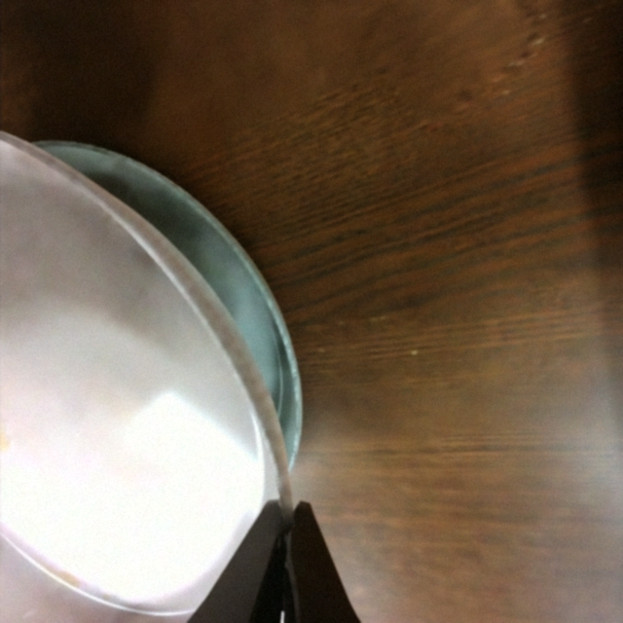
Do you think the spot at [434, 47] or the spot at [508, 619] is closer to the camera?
the spot at [434, 47]

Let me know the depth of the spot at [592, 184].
9.7cm

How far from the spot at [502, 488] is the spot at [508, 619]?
7.1cm

